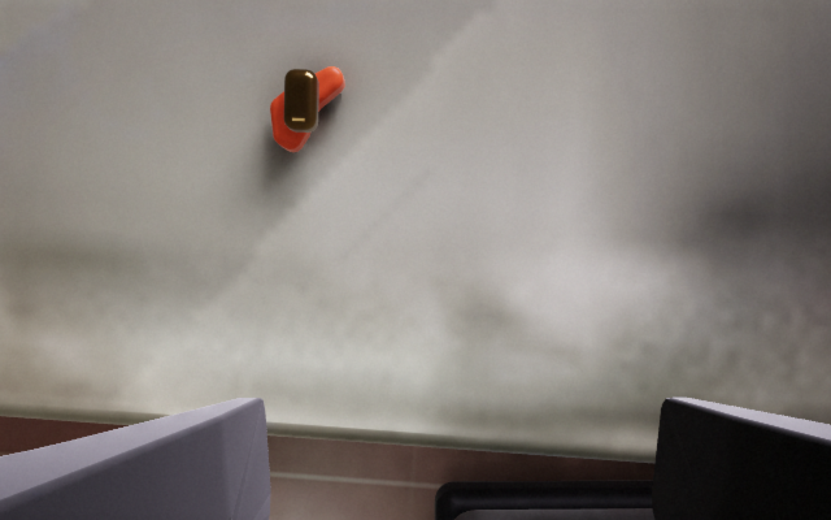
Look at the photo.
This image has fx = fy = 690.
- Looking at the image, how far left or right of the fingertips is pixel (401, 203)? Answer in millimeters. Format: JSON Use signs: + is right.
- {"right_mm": -9}
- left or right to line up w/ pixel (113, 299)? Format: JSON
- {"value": "left"}
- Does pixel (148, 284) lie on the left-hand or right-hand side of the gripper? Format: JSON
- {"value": "left"}
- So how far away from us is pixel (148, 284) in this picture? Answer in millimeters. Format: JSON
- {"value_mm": 172}
